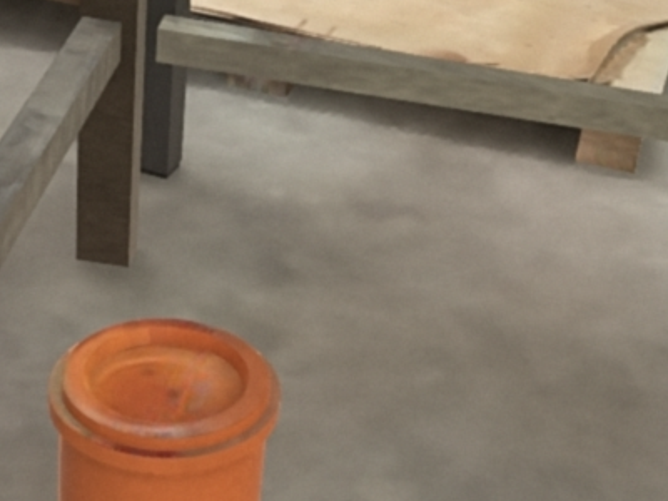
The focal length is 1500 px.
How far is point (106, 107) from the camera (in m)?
1.494
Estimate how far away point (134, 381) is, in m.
1.102
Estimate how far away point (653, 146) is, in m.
2.082
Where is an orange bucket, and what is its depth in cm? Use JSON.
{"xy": [184, 409], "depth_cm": 108.6}
